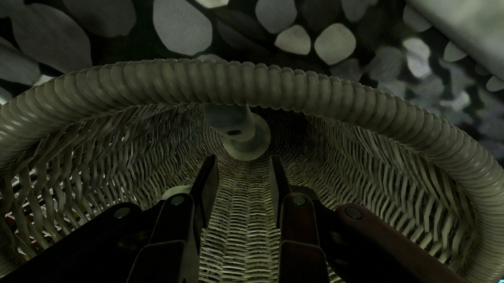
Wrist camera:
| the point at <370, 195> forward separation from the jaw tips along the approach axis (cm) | 3.7 |
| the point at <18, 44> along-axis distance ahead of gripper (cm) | 19.6 |
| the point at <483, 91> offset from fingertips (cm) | right: 38.4, then up: 2.2, then forward: 20.2 |
